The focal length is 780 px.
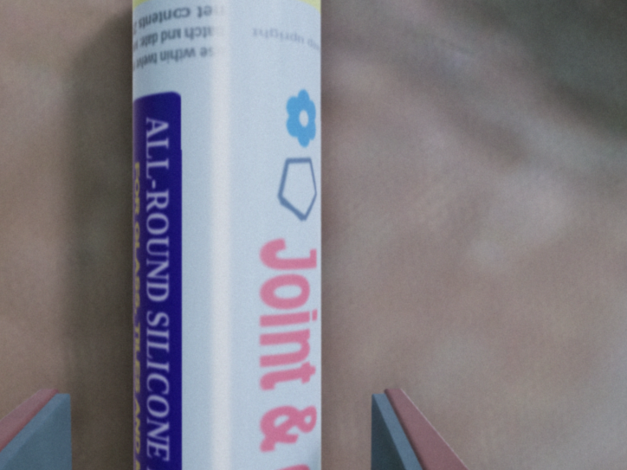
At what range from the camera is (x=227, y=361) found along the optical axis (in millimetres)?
173

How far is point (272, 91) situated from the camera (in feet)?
0.578

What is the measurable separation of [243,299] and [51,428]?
0.049m

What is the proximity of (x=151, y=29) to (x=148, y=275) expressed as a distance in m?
0.057

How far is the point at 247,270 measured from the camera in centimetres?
17.4

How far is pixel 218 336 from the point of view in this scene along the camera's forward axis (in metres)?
0.173

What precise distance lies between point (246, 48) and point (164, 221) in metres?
0.043

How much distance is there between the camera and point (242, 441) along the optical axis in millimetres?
174

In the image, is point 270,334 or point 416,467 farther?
point 270,334

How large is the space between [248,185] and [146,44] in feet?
0.137

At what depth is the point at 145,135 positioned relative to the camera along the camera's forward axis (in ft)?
0.591

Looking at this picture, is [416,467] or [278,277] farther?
[278,277]

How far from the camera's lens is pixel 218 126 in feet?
0.566

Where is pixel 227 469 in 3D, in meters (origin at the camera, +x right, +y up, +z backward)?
(-0.019, -0.052, -0.173)

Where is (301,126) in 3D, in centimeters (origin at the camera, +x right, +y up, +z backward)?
(-0.3, 2.5, -18.2)

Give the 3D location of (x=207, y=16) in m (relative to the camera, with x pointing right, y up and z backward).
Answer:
(-0.024, 0.049, -0.172)

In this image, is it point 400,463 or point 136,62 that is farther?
point 136,62

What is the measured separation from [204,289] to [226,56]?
0.052 meters

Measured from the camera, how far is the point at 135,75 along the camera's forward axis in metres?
0.185

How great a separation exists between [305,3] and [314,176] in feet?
0.133

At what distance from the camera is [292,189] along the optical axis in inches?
7.08
